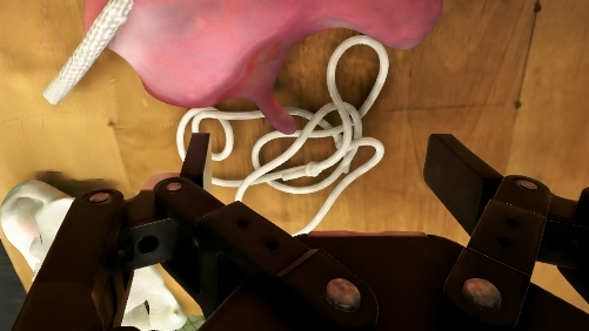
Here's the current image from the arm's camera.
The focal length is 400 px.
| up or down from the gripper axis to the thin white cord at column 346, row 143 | down |
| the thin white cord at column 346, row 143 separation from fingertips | 105 mm |
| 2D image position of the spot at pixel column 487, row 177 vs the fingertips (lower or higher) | lower |
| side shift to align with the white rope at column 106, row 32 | 111 mm left |
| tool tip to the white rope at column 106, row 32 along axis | 83 mm |
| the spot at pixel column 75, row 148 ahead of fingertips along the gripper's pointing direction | 151 mm |
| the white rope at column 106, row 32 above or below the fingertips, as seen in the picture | above |
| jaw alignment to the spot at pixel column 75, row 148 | 172 mm left; 78 mm down |
